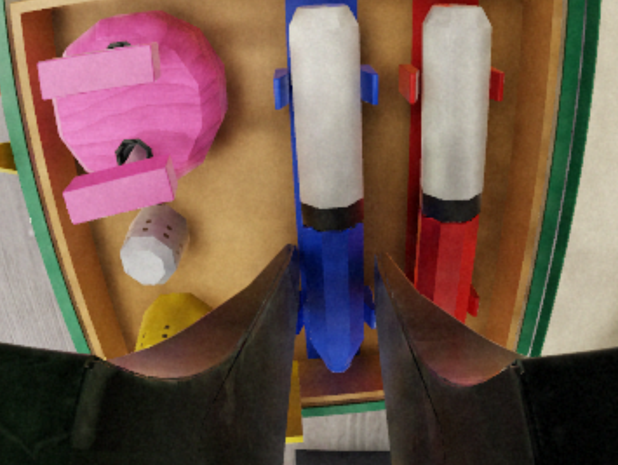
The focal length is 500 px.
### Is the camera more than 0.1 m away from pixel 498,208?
Yes

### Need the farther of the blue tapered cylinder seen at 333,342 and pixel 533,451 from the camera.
blue tapered cylinder seen at 333,342

